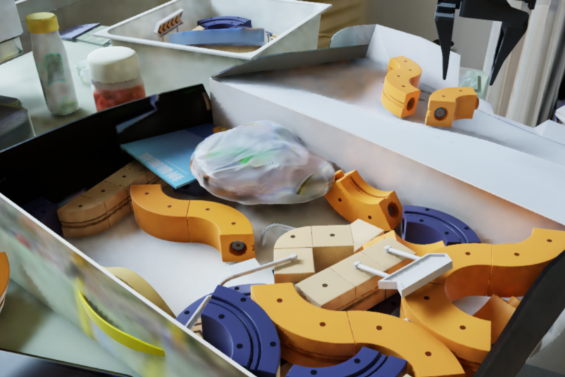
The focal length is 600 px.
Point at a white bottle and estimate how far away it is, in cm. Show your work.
Pixel: (50, 69)
Edges: (36, 67), (68, 59)
Span in pixels = sqrt((68 - 36)**2 + (67 - 59)**2) = 33 px
True span ~ 4.6 cm
Depth = focal length * true span / span in pixels = 600 * 4.6 / 33 = 83.6 cm
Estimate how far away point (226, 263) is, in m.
0.606
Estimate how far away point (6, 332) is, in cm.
52.7
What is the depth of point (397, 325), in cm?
43.8
